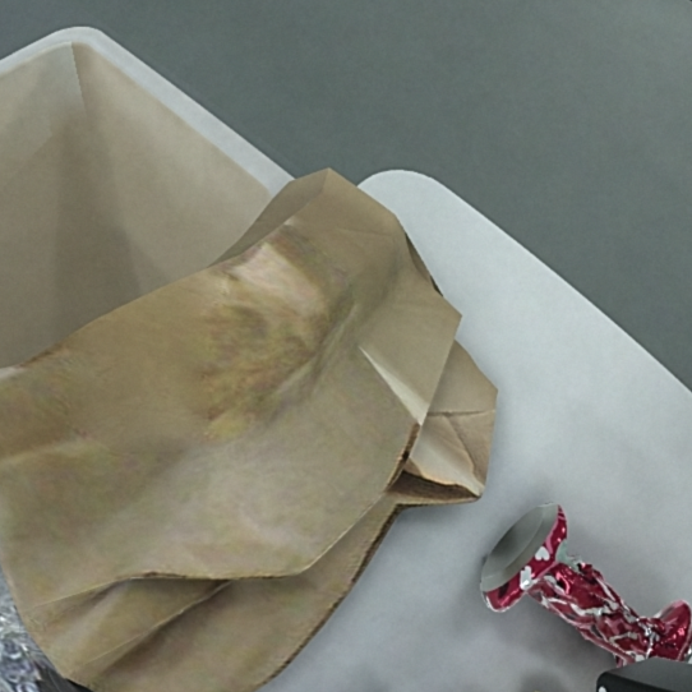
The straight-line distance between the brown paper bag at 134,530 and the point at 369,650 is 5.3 in.
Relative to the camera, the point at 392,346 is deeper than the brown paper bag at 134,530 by 2.6 in.
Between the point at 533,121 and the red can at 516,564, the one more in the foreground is the red can at 516,564.
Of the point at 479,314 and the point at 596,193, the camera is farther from the point at 596,193.
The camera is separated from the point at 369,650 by 10.3 in.
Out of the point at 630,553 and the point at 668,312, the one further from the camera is the point at 668,312.
